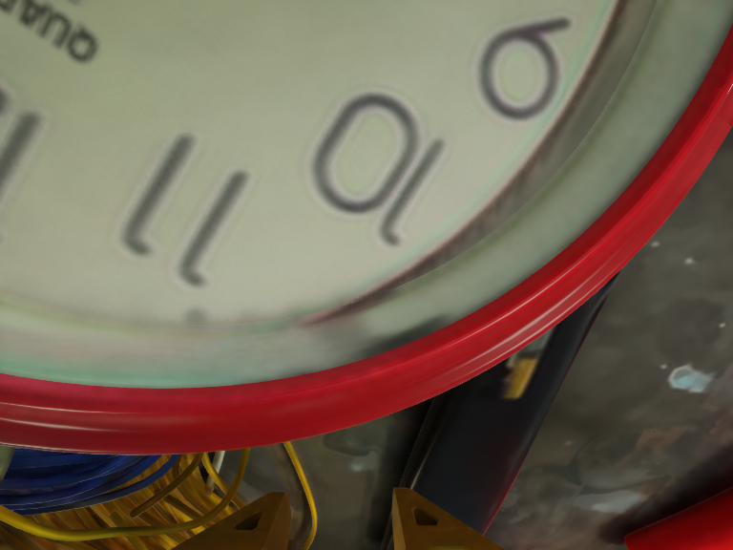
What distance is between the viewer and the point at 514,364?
0.432 ft

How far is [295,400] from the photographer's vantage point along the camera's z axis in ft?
0.23

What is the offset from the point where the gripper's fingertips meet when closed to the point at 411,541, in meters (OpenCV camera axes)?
(0.017, -0.006, -0.022)

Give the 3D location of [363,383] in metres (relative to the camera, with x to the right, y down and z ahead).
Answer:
(-0.001, 0.022, 0.072)

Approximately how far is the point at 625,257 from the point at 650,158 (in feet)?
0.07

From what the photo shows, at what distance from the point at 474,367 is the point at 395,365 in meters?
0.02

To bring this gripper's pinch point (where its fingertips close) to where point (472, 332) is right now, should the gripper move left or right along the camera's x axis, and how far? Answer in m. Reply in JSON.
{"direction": "right", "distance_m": 0.029}

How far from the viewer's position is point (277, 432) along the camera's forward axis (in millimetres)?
75

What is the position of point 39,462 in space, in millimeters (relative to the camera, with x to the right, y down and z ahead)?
(-98, 56, 109)

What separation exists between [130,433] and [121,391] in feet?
0.03

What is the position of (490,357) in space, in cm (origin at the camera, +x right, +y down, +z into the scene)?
(2.8, 1.9, 8.2)

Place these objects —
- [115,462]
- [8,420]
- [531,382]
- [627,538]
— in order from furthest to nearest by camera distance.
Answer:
[627,538] → [531,382] → [115,462] → [8,420]

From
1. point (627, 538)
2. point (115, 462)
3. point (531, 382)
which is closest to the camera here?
point (115, 462)

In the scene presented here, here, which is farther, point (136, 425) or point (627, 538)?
point (627, 538)

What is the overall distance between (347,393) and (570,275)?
2.10 inches

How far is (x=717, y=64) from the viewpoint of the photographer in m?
0.08

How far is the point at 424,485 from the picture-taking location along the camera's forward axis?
0.15 metres

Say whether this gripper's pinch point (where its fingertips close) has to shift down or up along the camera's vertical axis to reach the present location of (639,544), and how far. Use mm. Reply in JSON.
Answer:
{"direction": "down", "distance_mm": 70}

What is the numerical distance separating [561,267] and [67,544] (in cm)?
17.6

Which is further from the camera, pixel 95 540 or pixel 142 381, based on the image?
pixel 95 540

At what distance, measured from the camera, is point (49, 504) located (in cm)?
11.1

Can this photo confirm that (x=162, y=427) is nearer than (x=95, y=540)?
Yes

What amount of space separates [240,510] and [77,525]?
3.51 inches

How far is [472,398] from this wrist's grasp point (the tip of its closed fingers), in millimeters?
61

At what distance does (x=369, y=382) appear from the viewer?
0.238ft

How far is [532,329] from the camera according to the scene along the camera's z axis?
8.3 cm

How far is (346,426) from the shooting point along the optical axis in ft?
0.26
